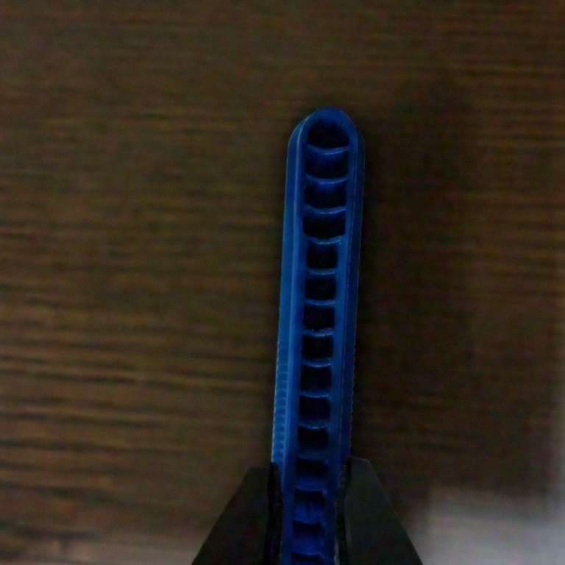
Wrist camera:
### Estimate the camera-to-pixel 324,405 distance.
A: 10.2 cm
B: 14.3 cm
A

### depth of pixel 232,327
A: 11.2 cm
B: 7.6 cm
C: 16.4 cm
A

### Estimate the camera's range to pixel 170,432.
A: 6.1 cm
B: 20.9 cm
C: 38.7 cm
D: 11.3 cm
D

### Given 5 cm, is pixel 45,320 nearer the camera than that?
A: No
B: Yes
A

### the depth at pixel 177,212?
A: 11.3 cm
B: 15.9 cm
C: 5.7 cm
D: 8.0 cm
A

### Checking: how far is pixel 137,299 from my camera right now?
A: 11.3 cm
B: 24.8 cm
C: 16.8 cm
A

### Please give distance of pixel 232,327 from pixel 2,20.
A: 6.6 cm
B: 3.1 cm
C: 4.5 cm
A

